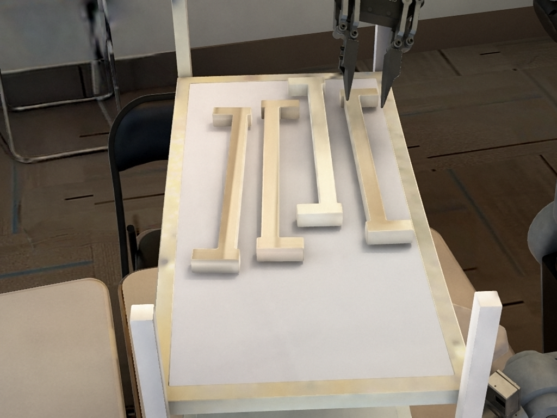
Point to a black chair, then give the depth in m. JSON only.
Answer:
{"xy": [147, 117], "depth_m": 2.063}

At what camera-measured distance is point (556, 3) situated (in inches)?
53.45

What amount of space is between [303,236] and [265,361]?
160mm

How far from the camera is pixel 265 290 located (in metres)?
0.779

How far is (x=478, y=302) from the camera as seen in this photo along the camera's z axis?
617 mm

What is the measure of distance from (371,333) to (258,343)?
9.4 cm

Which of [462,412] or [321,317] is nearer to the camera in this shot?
[462,412]

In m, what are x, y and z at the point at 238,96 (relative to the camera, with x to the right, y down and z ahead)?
(-0.046, -0.130, 1.042)

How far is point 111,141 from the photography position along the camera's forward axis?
2069 millimetres

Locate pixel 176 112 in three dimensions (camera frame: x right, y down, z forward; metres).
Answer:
(-0.115, -0.109, 1.014)

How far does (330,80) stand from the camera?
106.9cm

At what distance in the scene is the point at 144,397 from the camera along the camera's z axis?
654mm

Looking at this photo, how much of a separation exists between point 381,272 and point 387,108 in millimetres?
281

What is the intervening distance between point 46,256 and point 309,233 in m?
2.185

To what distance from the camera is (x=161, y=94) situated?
2077 mm

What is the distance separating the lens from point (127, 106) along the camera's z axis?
2.066m

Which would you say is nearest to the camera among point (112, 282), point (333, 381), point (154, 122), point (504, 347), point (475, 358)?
point (475, 358)

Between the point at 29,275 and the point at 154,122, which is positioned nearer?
the point at 154,122
